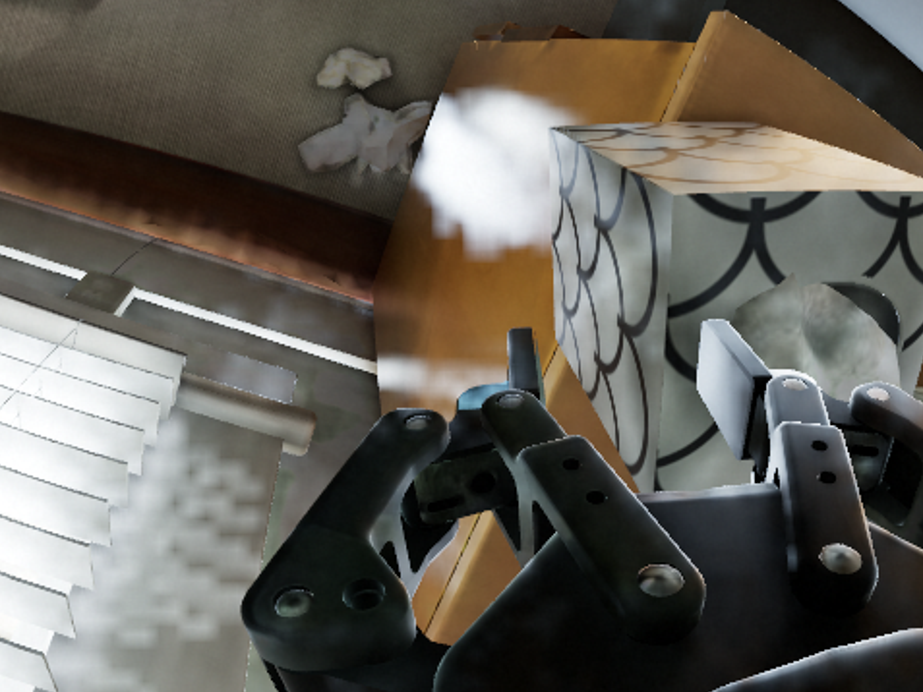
- wrist cam up-down from the gripper's centerline to pixel x=695, y=86: Up by 7.1 cm
- pixel x=494, y=557 up/down offset (gripper frame): Down by 20.8 cm
- required lateral move for pixel x=724, y=124: Right
- Image up/down needed from the tool axis for pixel x=724, y=124: Up
- lateral gap from the gripper to pixel x=695, y=86: Right by 6.2 cm
- forward distance from fingertips along the approach axis to pixel x=695, y=86: 14.5 cm
- pixel x=494, y=557 camera range: 39.3 cm
